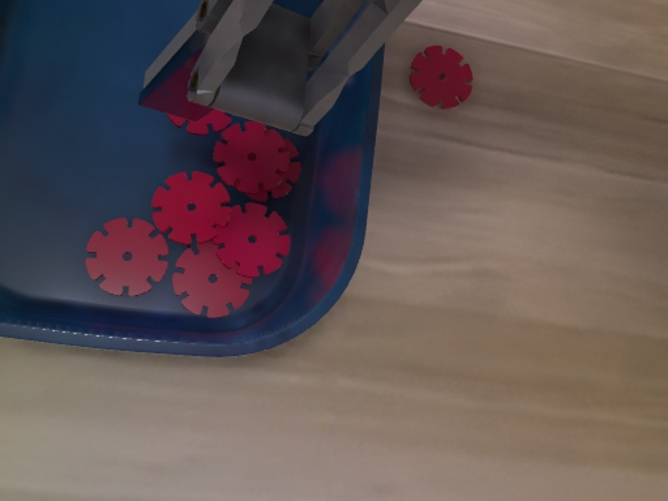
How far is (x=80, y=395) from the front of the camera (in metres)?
0.261

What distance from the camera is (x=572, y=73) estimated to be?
342mm

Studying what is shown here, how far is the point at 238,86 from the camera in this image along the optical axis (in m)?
0.155

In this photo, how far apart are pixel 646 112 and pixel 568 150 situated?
5.4 cm

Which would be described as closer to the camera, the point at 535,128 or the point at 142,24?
the point at 142,24

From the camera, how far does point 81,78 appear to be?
28.0cm

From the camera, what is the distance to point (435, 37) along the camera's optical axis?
32.8 centimetres

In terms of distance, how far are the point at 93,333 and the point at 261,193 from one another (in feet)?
0.348

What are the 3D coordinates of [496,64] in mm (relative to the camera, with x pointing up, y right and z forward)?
(93, 82, 333)

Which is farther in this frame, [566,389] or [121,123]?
[566,389]

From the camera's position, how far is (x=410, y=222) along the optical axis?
30.6 cm

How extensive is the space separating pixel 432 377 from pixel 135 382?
0.416 feet

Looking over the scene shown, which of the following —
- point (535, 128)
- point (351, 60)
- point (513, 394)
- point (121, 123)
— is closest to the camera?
point (351, 60)

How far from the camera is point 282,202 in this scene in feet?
0.950

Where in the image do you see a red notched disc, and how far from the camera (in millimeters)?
(198, 218), 274 millimeters

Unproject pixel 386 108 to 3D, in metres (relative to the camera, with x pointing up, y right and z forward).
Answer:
(0.067, 0.025, 0.314)

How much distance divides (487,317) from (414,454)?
7.0cm

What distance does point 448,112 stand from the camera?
0.321 meters
